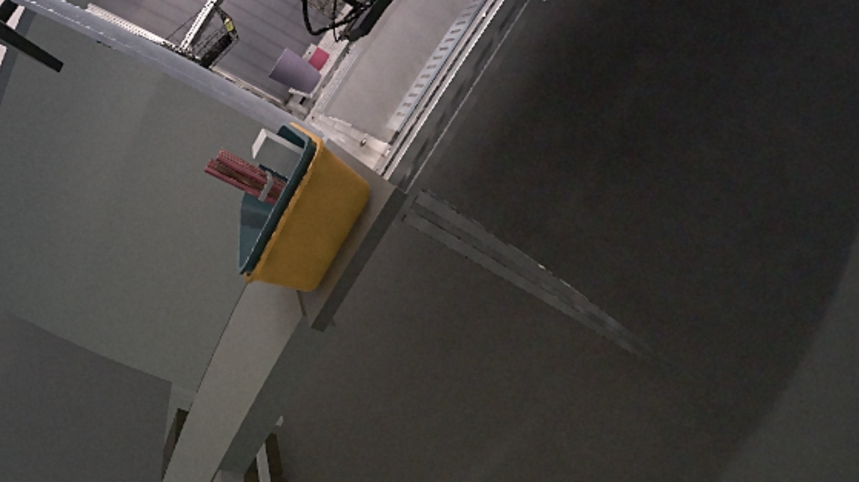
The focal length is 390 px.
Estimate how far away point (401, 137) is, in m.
0.30
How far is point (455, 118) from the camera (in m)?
0.29
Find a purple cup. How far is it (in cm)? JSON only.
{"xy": [301, 71], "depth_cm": 77.1}
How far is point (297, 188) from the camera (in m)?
0.26
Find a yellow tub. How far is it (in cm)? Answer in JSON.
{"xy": [309, 209], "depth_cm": 27.0}
